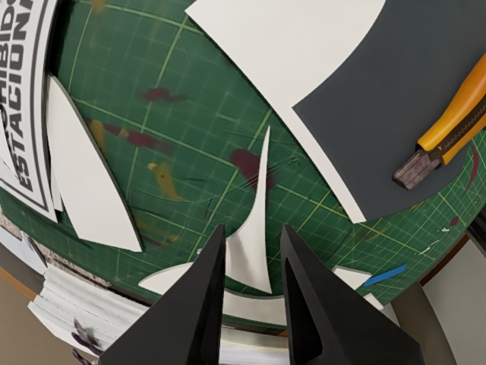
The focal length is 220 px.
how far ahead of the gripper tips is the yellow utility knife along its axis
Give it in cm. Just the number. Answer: 0.8
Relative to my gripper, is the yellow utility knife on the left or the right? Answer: right
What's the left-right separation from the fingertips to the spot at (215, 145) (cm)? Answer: 1.8 left
